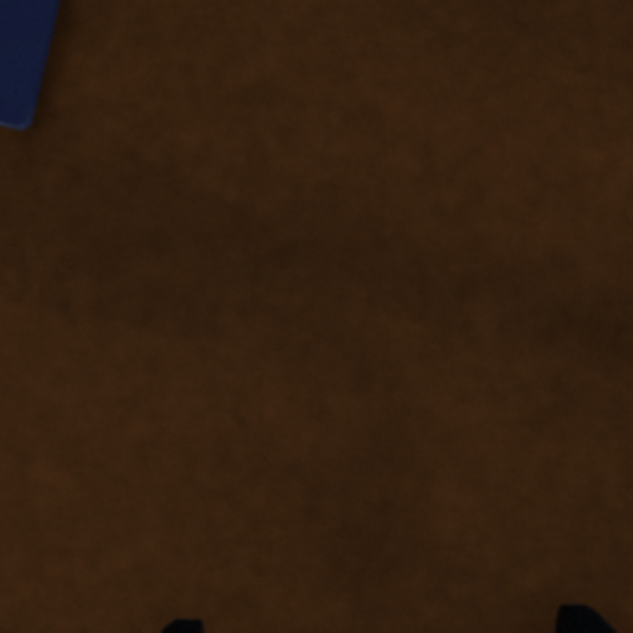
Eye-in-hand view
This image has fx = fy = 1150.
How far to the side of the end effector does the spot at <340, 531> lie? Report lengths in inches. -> left: 0.2 in
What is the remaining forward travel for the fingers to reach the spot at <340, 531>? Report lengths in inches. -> roughly 1.3 in
